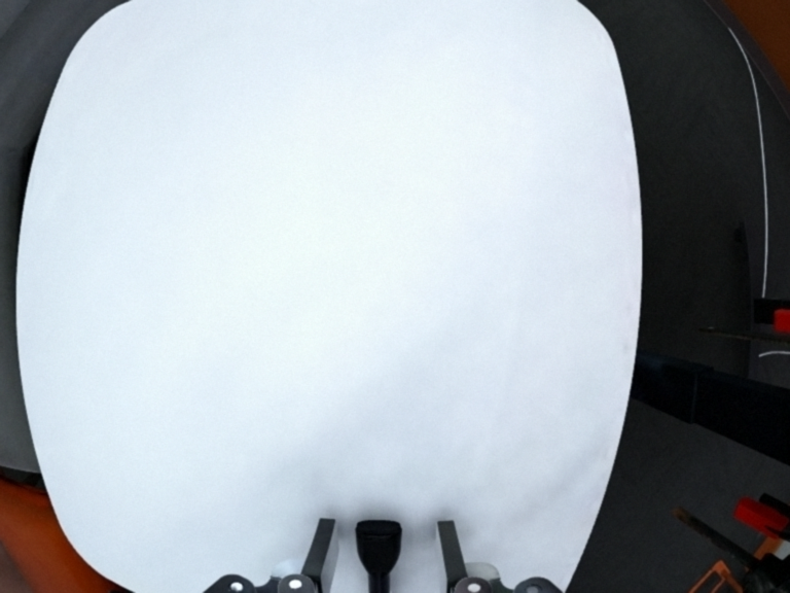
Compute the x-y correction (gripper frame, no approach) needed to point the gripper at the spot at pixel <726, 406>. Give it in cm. Right: 40.2 cm; down: 2.8 cm.
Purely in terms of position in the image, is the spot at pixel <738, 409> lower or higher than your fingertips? Higher.
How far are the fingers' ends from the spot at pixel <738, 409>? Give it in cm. 41.9 cm.
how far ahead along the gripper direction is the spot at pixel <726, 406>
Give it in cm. 13.3 cm.
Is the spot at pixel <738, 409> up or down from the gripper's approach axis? Down.
